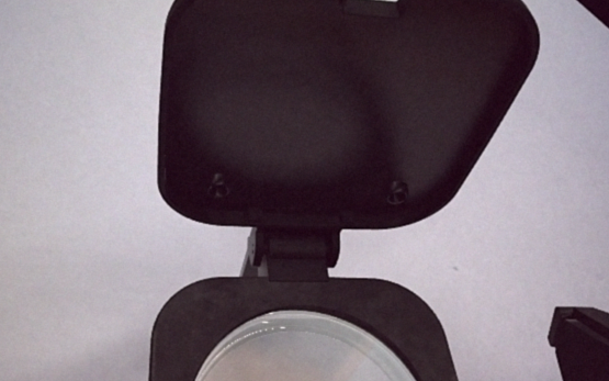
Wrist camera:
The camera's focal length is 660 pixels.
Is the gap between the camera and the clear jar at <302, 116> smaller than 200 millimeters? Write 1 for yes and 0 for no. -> 1
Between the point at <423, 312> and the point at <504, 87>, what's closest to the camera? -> the point at <504, 87>
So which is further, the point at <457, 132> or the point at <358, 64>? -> the point at <457, 132>
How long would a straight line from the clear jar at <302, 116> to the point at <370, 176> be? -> approximately 28 millimeters
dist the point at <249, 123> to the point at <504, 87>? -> approximately 55 millimeters
